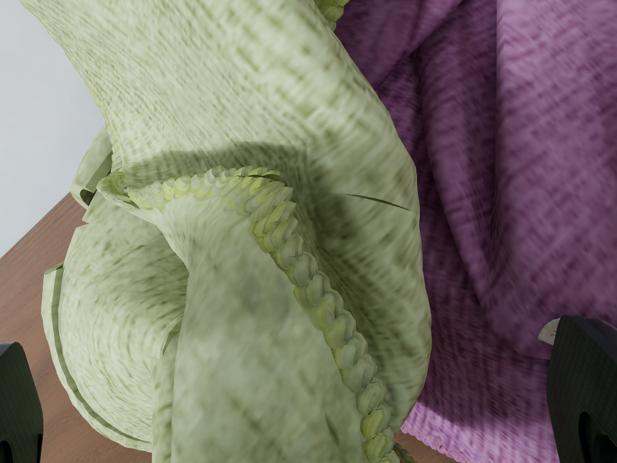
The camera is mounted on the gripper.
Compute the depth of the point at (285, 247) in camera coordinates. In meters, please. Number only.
0.092

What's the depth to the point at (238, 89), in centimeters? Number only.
10.9

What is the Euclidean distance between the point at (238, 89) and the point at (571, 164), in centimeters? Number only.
5.5

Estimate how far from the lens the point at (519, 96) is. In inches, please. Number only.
4.9

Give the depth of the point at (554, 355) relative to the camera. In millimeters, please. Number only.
95

